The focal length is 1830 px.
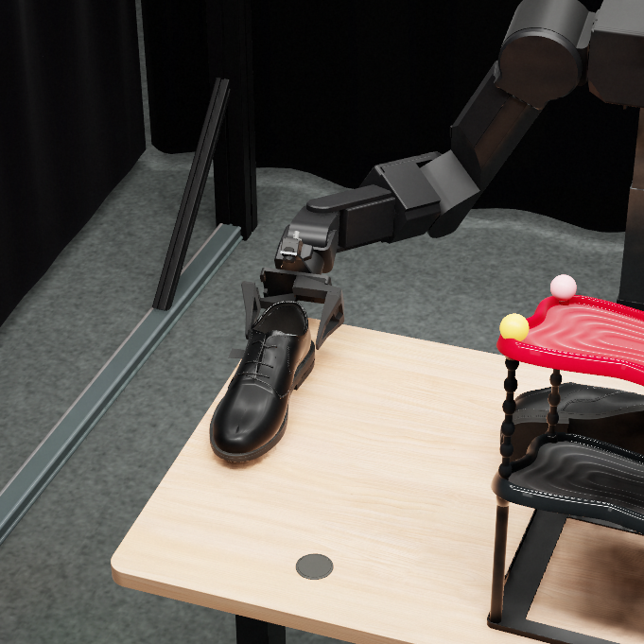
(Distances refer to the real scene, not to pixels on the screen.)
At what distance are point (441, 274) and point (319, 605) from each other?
1.927 m

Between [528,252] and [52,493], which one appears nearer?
[52,493]

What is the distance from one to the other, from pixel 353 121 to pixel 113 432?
3.323 ft

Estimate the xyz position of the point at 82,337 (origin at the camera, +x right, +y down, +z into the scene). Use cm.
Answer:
(-50.8, 3.2, 388.7)

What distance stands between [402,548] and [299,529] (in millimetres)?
136

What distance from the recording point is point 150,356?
382.6 cm

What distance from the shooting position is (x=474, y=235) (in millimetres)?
4208

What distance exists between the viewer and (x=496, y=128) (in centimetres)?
270.3

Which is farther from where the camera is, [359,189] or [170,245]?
[170,245]

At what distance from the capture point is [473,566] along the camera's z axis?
2277 millimetres

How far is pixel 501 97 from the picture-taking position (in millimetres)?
2665

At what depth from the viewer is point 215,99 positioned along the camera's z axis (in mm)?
3965

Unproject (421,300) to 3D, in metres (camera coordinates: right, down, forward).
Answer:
(0.217, -0.048, 3.993)

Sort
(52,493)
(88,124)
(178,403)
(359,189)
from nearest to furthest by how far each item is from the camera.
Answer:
(359,189) → (52,493) → (178,403) → (88,124)

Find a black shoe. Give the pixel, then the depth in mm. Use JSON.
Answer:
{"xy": [283, 329], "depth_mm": 2627}

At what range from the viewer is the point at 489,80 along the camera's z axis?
267.5cm

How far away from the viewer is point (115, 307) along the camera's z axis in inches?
156.56

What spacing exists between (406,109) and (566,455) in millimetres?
2033
